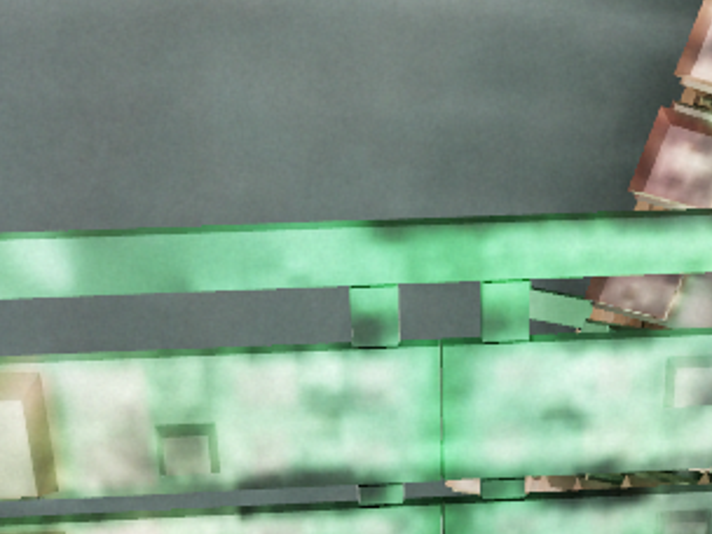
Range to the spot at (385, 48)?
16.7 centimetres
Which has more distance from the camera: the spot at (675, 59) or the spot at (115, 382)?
The spot at (675, 59)
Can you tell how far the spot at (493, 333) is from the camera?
9.1 centimetres
